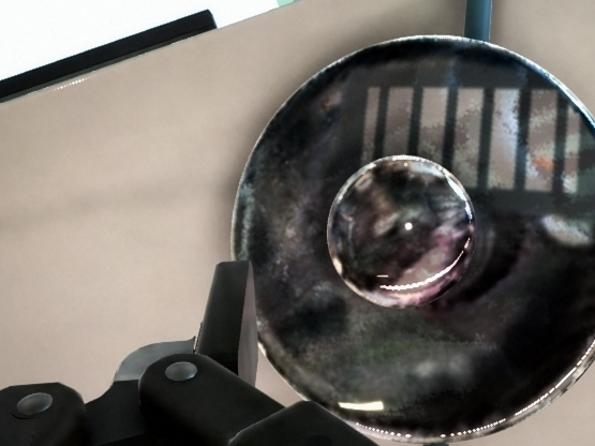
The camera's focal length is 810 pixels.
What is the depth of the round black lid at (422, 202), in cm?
25.1
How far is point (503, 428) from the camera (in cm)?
24.1
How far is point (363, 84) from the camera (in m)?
0.258
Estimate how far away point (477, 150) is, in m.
0.244
